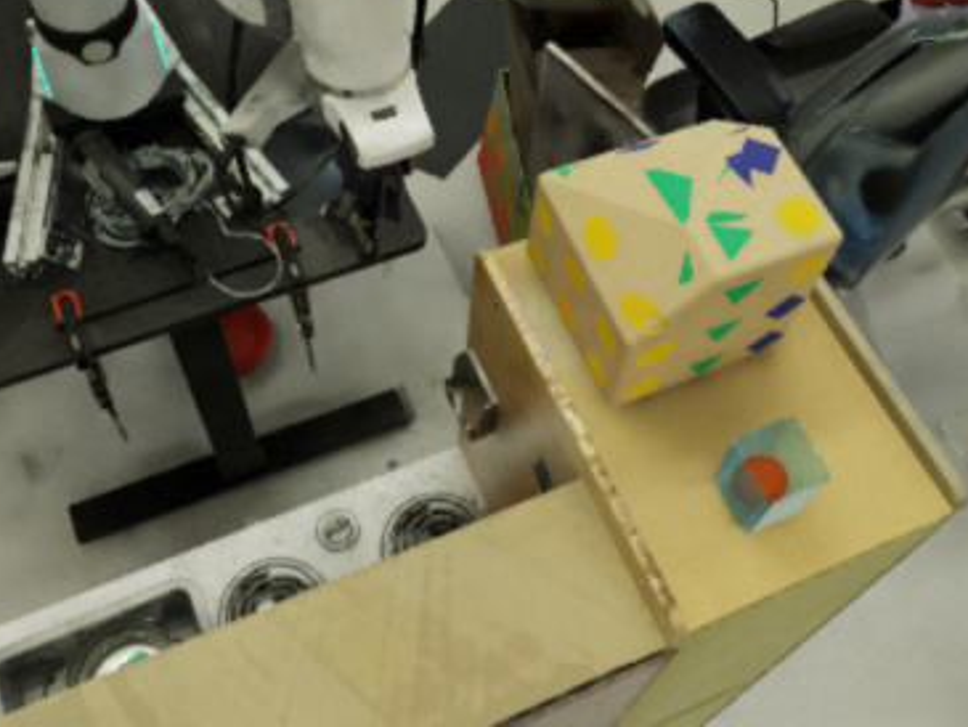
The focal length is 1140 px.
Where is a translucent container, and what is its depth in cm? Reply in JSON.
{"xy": [754, 516], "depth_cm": 90.4}
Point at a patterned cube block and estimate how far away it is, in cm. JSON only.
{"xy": [712, 271], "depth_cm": 85.4}
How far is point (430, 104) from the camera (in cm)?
244.6
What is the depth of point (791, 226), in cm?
87.5
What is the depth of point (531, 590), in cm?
92.9
